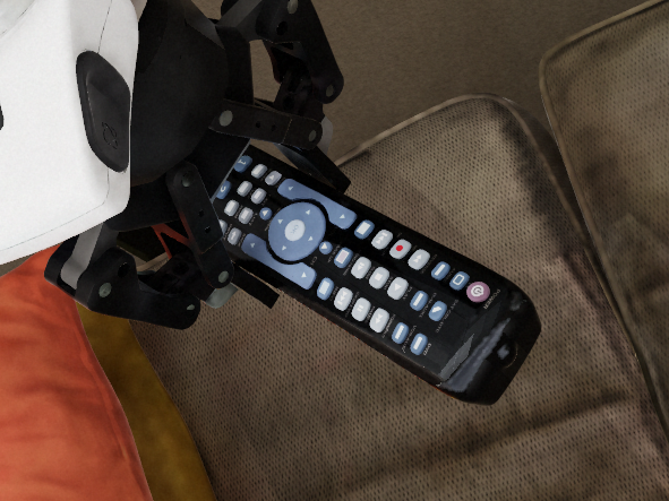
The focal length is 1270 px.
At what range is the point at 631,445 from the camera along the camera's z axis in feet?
2.40

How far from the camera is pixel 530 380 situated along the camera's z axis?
76.2 cm

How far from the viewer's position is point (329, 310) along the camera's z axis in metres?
0.50

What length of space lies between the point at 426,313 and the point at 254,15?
0.416 feet

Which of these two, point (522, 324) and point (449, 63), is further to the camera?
point (449, 63)

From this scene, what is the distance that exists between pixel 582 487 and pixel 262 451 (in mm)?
217

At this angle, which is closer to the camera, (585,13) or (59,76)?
(59,76)

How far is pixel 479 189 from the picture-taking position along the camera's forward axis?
82.8 centimetres

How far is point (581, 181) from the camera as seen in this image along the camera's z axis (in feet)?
2.62

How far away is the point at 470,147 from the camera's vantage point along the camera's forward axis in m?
0.85

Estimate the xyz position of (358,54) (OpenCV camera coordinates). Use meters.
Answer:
(0.029, -0.235, 1.523)

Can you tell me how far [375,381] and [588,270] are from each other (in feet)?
0.50

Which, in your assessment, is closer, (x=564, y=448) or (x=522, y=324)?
(x=522, y=324)

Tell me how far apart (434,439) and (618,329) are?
130 millimetres

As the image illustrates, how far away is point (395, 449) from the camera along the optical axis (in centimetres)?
78.3

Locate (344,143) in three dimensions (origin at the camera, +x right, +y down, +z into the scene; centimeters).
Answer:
(1.2, -12.6, 148.7)

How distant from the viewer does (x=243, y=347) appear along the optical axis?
0.87 m

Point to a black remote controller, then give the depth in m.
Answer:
[421, 288], 0.480 m
